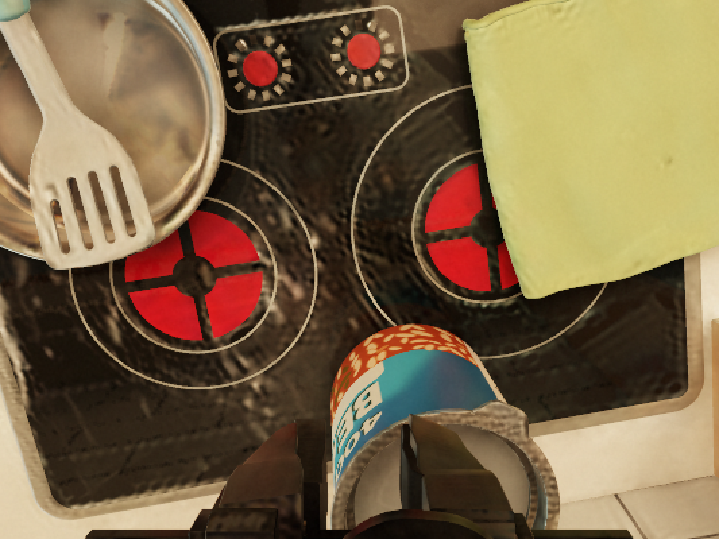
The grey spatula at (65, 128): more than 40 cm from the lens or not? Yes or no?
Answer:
no
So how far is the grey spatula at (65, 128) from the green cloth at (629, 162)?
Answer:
19.5 cm
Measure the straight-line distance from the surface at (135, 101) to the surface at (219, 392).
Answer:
11.3 cm
